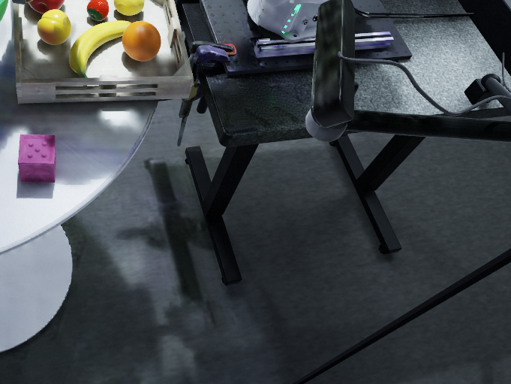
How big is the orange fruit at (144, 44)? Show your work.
Real size ≈ 7.1 cm
Opposite edges: (127, 27), (155, 55)
Apparent size = sqrt((155 - 127)^2 + (55 - 27)^2) = 40 px
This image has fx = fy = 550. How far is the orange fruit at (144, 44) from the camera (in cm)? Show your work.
Distance from the camera = focal length * real size / apparent size = 550 * 7.1 / 40 = 97.6 cm
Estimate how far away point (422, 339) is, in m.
2.003
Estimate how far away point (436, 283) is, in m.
2.136
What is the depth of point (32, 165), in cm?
82.8
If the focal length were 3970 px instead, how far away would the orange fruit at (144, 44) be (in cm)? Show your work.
Distance from the camera = focal length * real size / apparent size = 3970 * 7.1 / 40 = 704.7 cm
